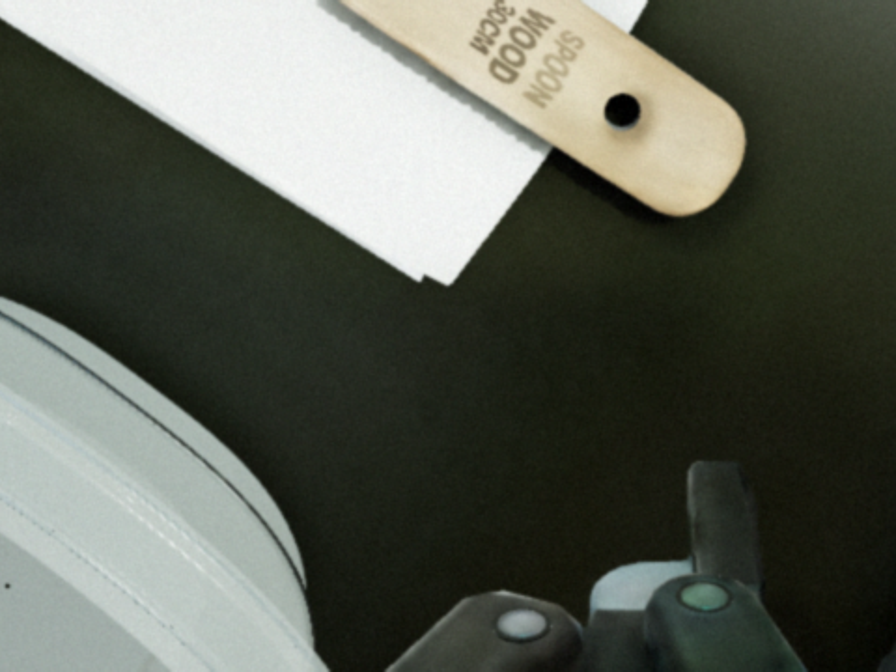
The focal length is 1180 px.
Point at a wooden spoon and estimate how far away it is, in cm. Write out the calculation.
Location: (531, 81)
Edge pixels: (516, 121), (590, 7)
Apparent size = √((590 − 516)² + (121 − 7)²) = 136 px
True size ≈ 2.2 cm
Depth = focal length × true size ÷ apparent size = 1180 × 2.2 ÷ 136 = 19.1 cm
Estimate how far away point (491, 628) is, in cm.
11.5
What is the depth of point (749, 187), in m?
0.208
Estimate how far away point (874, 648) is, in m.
0.232
